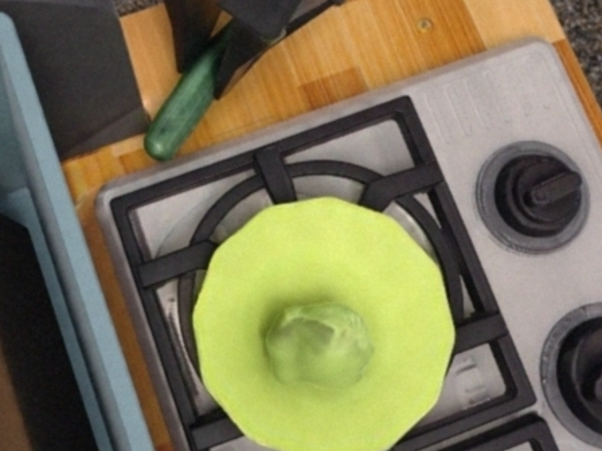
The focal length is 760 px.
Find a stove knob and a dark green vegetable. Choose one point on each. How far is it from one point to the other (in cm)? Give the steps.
Stove knob: at (548, 203), depth ≈ 31.2 cm
Dark green vegetable: at (176, 109), depth ≈ 32.5 cm
Difference in the image plane ≈ 15.8 cm
Depth difference = 32.5 - 31.2 = 1.3 cm
Distance = √(difference in the image plane² + depth difference²) = √(15.8² + 1.3²) = 15.9 cm
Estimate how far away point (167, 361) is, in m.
0.299
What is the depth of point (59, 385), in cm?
23.7
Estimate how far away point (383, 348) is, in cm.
29.0
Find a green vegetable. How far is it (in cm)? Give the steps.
Position in the image: (303, 344)
Opposite edges: (266, 346), (374, 346)
Size in pixels = 374 - 266 = 108 px
Real size ≈ 3.8 cm
Distance = focal length · real size / size in pixels = 760 · 3.8 / 108 = 26.7 cm
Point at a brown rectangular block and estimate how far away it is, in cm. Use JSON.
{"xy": [0, 404], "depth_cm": 18.2}
